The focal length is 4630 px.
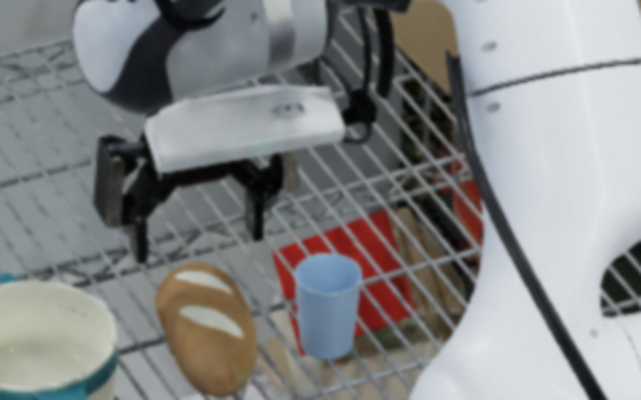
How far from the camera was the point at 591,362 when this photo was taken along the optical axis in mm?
2608

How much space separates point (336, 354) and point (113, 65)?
40.4cm

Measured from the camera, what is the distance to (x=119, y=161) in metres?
3.27

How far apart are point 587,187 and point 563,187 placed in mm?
14

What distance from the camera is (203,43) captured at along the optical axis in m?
3.07

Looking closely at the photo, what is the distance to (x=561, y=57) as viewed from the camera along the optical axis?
2625 mm

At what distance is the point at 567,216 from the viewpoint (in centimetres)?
261.7

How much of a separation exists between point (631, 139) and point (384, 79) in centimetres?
57.3

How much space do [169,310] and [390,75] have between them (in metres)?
0.29

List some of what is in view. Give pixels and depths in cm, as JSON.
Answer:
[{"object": "brown bread loaf", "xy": [216, 324], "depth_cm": 333.0}, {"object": "white pot", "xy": [17, 358], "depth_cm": 337.6}]

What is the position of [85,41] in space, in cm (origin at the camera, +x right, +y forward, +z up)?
(-15.6, 307.9, 10.5)

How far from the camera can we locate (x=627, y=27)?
8.683 feet

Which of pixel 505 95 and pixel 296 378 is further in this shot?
pixel 296 378

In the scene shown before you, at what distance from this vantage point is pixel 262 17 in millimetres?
3084

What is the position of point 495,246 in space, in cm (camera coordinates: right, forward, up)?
(10.0, 264.3, -2.6)

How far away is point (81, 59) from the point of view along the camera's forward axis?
3092 millimetres
